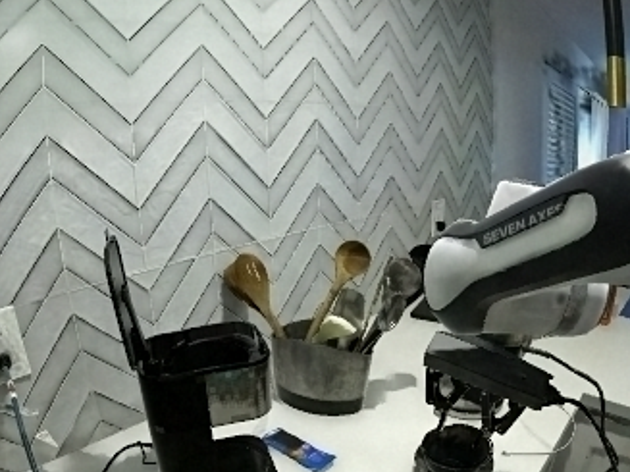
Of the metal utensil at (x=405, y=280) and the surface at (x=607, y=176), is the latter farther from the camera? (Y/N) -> N
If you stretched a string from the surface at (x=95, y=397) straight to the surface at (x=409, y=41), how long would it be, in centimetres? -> They're about 123.0 centimetres apart.
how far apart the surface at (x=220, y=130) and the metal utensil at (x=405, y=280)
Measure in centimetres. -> I'd say 44.5 centimetres.
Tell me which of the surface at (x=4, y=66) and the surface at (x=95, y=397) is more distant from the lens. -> The more distant is the surface at (x=95, y=397).
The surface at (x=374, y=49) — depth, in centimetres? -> Roughly 113.9 centimetres.
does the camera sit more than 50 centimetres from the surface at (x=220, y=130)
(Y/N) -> Y
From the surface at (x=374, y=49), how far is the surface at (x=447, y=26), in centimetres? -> The distance is about 46.0 centimetres.
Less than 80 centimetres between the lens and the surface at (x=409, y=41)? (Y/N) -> N
